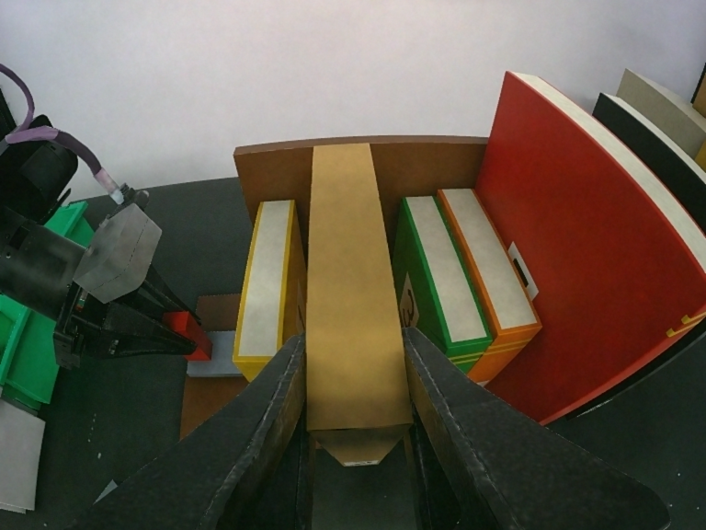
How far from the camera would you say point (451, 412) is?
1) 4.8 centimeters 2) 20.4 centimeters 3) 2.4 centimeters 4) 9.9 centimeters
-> 1
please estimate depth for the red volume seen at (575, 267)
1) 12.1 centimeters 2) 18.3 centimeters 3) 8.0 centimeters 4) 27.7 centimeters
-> 1
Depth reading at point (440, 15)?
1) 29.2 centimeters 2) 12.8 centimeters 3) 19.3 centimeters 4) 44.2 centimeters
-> 1
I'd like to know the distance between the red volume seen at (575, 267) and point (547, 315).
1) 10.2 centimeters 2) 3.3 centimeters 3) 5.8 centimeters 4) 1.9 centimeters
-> 2
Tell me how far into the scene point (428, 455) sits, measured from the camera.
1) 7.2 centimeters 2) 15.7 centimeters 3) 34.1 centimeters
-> 1
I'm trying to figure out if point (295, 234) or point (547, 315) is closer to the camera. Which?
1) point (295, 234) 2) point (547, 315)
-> 2
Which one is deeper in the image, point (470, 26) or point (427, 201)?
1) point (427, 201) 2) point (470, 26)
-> 2
